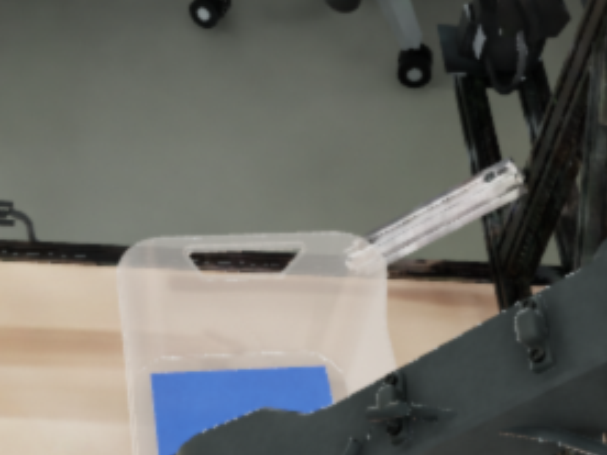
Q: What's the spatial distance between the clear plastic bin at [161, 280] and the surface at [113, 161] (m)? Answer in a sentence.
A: The surface at [113, 161] lies at a distance from the clear plastic bin at [161, 280] of about 1.41 m.
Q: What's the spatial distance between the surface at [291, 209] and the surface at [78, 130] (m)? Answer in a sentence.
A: The surface at [78, 130] lies at a distance from the surface at [291, 209] of about 0.42 m.
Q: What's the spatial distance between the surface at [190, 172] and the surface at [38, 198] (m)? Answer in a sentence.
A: The surface at [38, 198] lies at a distance from the surface at [190, 172] of about 0.27 m.
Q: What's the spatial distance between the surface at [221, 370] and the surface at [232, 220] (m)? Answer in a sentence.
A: The surface at [232, 220] lies at a distance from the surface at [221, 370] of about 1.28 m.
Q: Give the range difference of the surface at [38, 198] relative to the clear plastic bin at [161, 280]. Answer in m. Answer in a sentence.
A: Taking the clear plastic bin at [161, 280] as the reference, the surface at [38, 198] is farther away by 1.30 m.
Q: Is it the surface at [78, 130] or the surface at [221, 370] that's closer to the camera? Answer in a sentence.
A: For the surface at [78, 130] versus the surface at [221, 370], closer to the camera is the surface at [221, 370].
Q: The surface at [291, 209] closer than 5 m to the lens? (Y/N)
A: Y
